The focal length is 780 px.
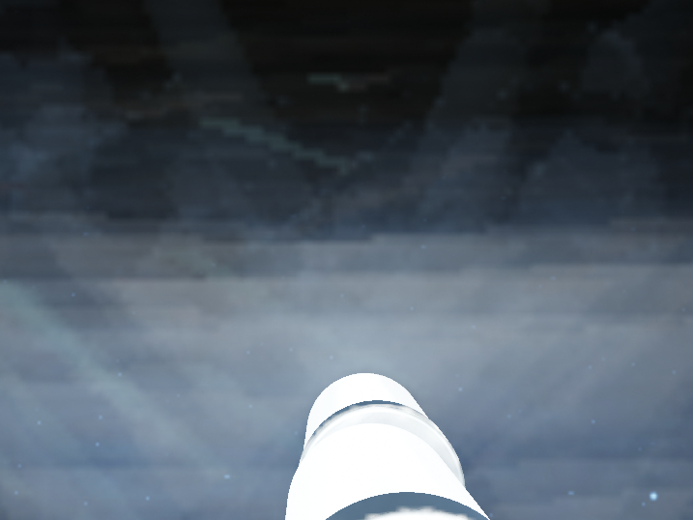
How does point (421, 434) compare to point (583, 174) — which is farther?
point (583, 174)

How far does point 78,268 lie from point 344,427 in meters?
0.140

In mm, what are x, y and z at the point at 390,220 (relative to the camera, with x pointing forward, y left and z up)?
(296, -17, 15)

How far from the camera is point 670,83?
11.86 inches

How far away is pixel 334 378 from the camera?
11.53 inches

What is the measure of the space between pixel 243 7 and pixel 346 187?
0.262ft

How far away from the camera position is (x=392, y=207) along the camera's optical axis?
0.296 m

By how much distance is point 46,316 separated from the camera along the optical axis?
11.46 inches

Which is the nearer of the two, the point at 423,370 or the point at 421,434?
the point at 421,434

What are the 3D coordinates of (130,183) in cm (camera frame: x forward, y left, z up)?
(29.4, 8.2, 2.9)

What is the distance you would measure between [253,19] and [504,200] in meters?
0.117

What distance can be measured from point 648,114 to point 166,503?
23.2 cm

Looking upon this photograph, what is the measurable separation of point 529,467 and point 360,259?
99mm

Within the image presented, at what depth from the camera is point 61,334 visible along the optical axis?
291 mm

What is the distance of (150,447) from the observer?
290mm

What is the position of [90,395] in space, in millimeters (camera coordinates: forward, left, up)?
(290, 96, -51)

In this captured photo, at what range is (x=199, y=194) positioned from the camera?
295 millimetres

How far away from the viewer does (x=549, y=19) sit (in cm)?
30.1

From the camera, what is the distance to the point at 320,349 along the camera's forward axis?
293mm

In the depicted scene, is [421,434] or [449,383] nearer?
[421,434]

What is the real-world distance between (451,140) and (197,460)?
0.153 meters
